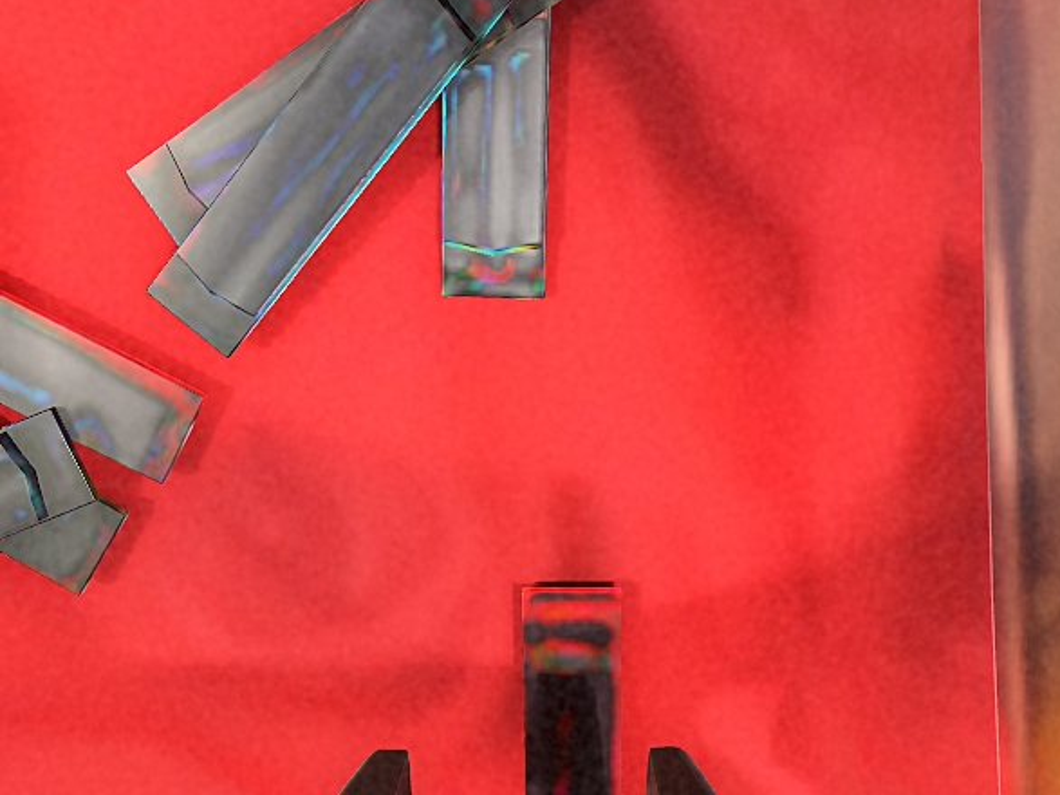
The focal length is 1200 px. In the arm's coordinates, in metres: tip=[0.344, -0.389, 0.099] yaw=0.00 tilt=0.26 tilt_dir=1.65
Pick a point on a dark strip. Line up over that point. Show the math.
Dark strip: pixel (576, 756)
Spot straight below the gripper: (534, 721)
Gap right in the picture ≈ 0.005 m
Gap up in the picture ≈ -0.004 m
Picture right, in the arm's axes = (cos(yaw), sin(yaw)) = (cos(0.00), sin(0.00)) = (1.000, 0.000)
Picture up, in the arm's axes = (-sin(yaw), cos(yaw)) = (0.000, 1.000)
Move = gap right × picture right + gap up × picture up = 0.005 × (1.000, 0.000) + (-0.004) × (0.000, 1.000) = (0.005, -0.004) m
Target = tip + move = (0.344, -0.389) + (0.005, -0.004) = (0.349, -0.393) m
Distance to move = √(0.005² + (-0.004)²) = 0.006 m
Lined up before moving (within 0.02 m)? 0.006 < 0.02, so yes
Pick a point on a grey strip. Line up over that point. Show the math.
Grey strip: pixel (407, 60)
Spot straight below the gripper: (534, 721)
Gap right in the picture ≈ -0.011 m
Gap up in the picture ≈ 0.065 m
Picture right, in the arm's axes = (cos(yaw), sin(yaw)) = (cos(0.00), sin(0.00)) = (1.000, 0.000)
Picture up, in the arm's axes = (-sin(yaw), cos(yaw)) = (0.000, 1.000)
Move = gap right × picture right + gap up × picture up = -0.011 × (1.000, 0.000) + 0.065 × (0.000, 1.000) = (-0.011, 0.065) m
Target = tip + move = (0.344, -0.389) + (-0.011, 0.065) = (0.333, -0.324) m
Distance to move = √((-0.011)² + 0.065²) = 0.066 m
Lined up before moving (within 0.02 m)? 0.066 ≥ 0.02, so no
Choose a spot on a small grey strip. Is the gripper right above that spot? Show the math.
Small grey strip: pixel (150, 416)
Spot straight below the gripper: (534, 721)
Gap right in the picture ≈ -0.037 m
Gap up in the picture ≈ 0.032 m
Picture right, in the arm's axes = (cos(yaw), sin(yaw)) = (cos(0.00), sin(0.00)) = (1.000, 0.000)
Picture up, in the arm's axes = (-sin(yaw), cos(yaw)) = (0.000, 1.000)
Move = gap right × picture right + gap up × picture up = -0.037 × (1.000, 0.000) + 0.032 × (0.000, 1.000) = (-0.037, 0.032) m
Target = tip + move = (0.344, -0.389) + (-0.037, 0.032) = (0.307, -0.357) m
Distance to move = √((-0.037)² + 0.032²) = 0.049 m
Lined up (within 0.02 m)? 0.049 ≥ 0.02, so no
